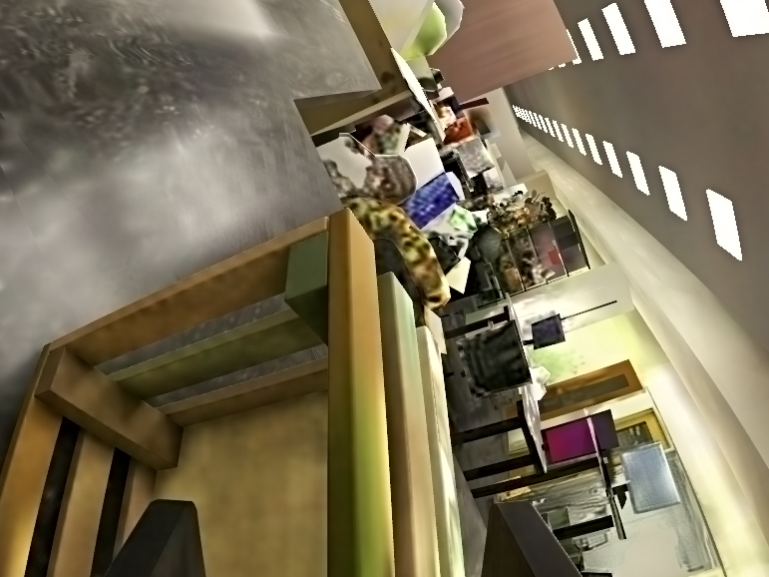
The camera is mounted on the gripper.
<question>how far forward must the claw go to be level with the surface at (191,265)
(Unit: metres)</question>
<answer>0.166 m from the fingertips.</answer>
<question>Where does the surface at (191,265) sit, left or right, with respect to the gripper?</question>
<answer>Left.</answer>
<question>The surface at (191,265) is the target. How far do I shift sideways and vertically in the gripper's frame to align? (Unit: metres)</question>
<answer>Shift 0.070 m left and 0.039 m up.</answer>
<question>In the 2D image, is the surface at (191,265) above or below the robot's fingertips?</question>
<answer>The surface at (191,265) appears above the robot's fingertips in the 2D image.</answer>
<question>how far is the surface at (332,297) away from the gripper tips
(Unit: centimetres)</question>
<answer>Distance is 4.5 cm.</answer>
